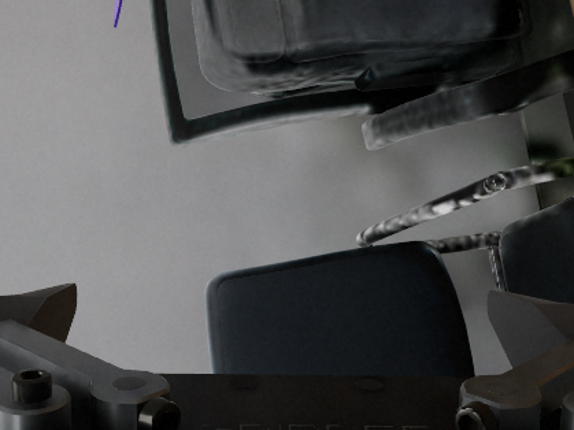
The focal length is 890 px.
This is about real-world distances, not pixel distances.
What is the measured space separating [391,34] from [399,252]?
1.182 feet

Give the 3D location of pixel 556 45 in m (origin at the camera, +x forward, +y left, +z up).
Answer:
(1.174, -0.356, 0.224)

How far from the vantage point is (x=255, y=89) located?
1.290m

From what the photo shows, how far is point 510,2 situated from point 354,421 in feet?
3.828

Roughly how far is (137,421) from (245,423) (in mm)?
16

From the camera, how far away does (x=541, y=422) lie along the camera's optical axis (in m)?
0.131

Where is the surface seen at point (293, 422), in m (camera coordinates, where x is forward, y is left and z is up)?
(0.129, -0.001, -0.030)

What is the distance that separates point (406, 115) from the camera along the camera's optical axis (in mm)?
1174

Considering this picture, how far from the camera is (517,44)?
1.259 meters

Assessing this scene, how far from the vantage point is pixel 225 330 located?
4.544ft

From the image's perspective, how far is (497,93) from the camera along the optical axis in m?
1.040

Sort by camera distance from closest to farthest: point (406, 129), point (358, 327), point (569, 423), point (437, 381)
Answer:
point (569, 423) → point (437, 381) → point (406, 129) → point (358, 327)

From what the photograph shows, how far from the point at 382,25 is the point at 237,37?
0.654 feet

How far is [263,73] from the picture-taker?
123.0 cm

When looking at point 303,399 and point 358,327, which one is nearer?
point 303,399

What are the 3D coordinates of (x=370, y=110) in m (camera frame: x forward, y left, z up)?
(1.292, -0.122, 0.153)

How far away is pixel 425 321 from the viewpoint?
138.2 cm

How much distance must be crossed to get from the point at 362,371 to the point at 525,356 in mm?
1196

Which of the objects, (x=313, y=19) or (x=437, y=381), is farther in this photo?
(x=313, y=19)

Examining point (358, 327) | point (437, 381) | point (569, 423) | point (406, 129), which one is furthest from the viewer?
point (358, 327)

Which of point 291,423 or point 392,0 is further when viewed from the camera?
point 392,0

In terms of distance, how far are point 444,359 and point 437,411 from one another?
1.271m

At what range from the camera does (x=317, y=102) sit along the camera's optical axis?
4.233 ft
